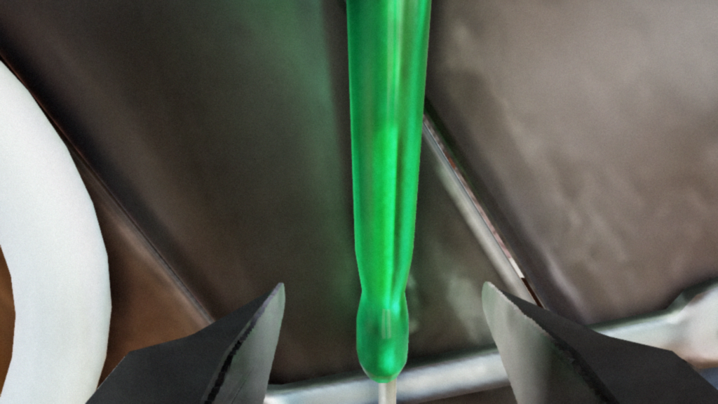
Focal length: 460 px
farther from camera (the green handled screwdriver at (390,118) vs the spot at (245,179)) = spot at (245,179)
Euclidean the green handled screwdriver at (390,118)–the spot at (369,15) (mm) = 19
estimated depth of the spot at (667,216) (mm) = 118
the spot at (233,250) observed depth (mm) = 122
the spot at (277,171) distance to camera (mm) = 116
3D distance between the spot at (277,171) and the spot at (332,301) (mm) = 38
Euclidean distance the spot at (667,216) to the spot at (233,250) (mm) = 113
